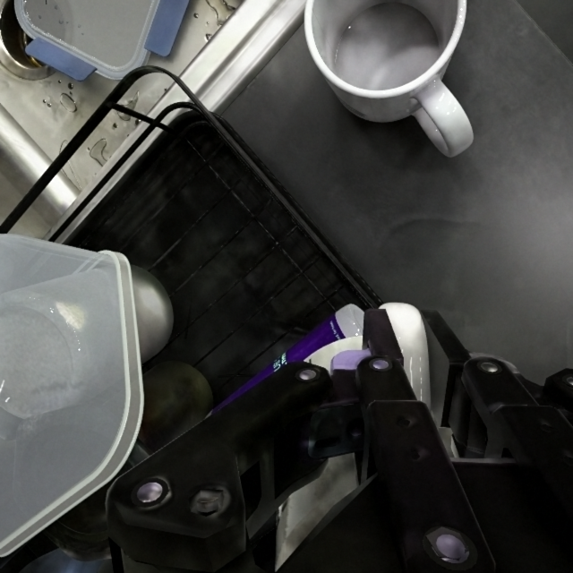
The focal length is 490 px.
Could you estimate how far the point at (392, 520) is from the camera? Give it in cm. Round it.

It's about 7 centimeters away.

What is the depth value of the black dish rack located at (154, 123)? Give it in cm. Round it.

Looks like 33 centimeters.

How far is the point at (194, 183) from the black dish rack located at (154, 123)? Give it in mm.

Somewhere around 75 millimeters.

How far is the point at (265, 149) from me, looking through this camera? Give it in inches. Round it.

Maybe 16 inches.

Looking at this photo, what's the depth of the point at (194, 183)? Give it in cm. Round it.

Approximately 40 centimeters.

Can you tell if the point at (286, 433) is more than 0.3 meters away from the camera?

no

